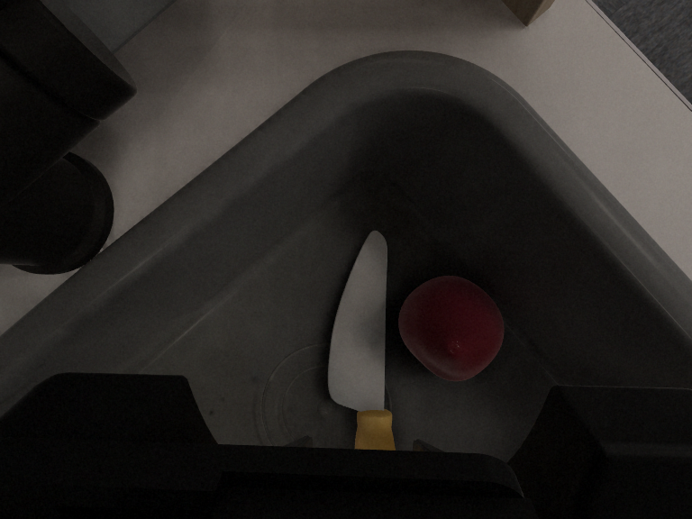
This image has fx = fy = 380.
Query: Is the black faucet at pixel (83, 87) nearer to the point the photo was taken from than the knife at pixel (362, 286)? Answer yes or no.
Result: Yes.
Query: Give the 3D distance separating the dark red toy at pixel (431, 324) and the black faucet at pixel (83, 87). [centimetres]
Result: 11.4 cm.
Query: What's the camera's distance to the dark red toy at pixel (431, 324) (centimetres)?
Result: 13.2 cm.
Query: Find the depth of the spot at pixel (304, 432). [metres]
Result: 0.169 m.
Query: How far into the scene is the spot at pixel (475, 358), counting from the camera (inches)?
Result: 5.1 in.
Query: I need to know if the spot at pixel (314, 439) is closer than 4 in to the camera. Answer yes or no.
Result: No.
